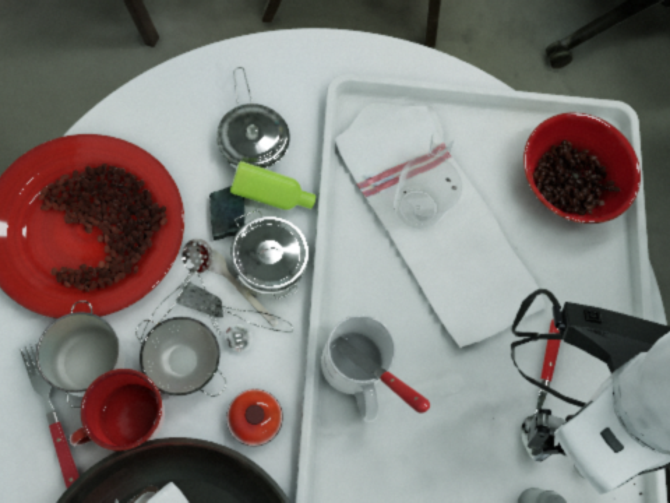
What's the depth of the clear cup at <438, 178> in this frame?
[A] 39.1 inches
[B] 19.7 inches
A
How far does the camera sit from the red bowl at <623, 172>?
[A] 40.5 inches
[B] 74.8 inches
A
The surface at <383, 171> vs the red handled fork at <67, 461>: how much deeper into the scene is the first?
[A] 10.2 inches
[B] 16.4 inches
[C] 26.3 inches
[D] 6.3 inches
D
